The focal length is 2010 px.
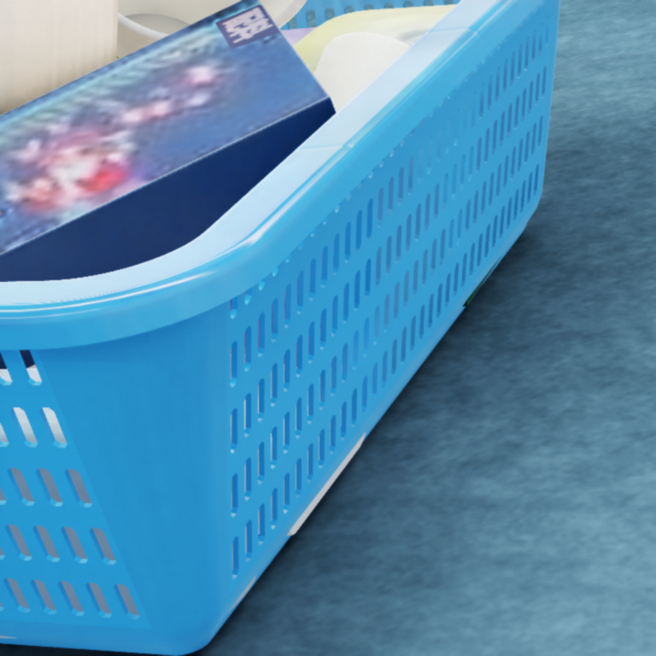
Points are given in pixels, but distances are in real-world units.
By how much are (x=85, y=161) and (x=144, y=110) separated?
0.069 feet

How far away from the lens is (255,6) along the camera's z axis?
1.721 feet

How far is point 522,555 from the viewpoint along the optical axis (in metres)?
0.490

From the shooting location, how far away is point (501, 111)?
0.615 metres

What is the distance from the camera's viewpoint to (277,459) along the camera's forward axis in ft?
1.590

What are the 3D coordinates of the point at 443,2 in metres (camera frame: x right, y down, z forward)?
(0.040, -0.112, 0.691)

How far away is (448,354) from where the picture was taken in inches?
23.92

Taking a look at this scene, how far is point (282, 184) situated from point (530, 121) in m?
0.230

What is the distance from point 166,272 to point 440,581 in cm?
12.8

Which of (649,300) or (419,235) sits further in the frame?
(649,300)

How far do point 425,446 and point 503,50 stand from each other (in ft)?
0.423

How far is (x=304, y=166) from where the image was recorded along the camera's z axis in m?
0.443

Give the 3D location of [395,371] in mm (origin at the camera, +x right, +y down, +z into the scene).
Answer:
(19, 12, 562)

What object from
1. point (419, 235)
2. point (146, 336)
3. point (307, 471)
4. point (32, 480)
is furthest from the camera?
point (419, 235)

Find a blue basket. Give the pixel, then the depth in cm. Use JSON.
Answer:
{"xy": [100, 347], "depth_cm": 41.5}

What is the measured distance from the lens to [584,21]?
920 mm

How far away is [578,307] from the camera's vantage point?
2.042 feet

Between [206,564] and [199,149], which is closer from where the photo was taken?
[206,564]
